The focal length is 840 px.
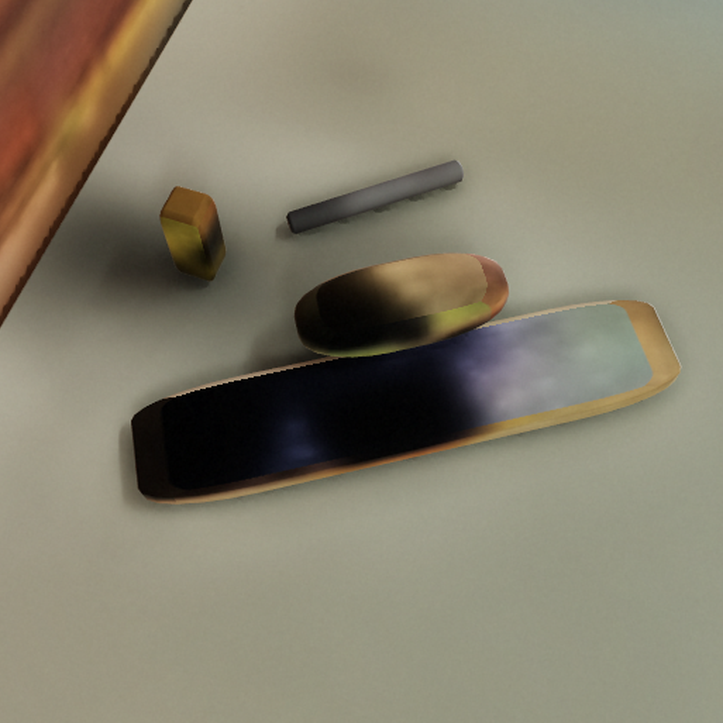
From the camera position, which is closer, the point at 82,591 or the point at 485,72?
the point at 82,591

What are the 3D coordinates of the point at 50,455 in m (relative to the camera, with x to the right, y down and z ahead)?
(-0.117, 0.036, 0.318)

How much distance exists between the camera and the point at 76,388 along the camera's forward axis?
1.081 ft

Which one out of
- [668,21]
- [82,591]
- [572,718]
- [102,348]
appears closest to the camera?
[572,718]

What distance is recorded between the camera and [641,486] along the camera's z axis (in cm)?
30.6

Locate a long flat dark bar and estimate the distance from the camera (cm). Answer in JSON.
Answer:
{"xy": [447, 372], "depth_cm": 31.5}

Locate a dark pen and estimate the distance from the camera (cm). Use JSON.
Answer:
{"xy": [416, 186], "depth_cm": 35.5}

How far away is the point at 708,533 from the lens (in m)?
0.298

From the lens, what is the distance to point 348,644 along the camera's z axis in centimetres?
28.6

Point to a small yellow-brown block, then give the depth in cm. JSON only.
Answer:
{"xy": [196, 251], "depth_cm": 32.4}

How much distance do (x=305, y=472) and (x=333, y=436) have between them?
1.7 cm

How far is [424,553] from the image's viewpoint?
298 millimetres

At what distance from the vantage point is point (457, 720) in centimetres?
27.5

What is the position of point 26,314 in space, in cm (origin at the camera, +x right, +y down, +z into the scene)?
(-13.7, -1.9, 34.4)

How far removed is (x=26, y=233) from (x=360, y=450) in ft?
0.629

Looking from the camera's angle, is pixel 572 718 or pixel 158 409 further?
pixel 158 409

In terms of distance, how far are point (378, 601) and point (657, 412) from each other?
0.419 ft

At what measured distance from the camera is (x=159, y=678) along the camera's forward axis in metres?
0.284

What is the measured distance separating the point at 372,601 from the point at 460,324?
103 mm

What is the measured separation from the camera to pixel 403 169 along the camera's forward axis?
369 millimetres
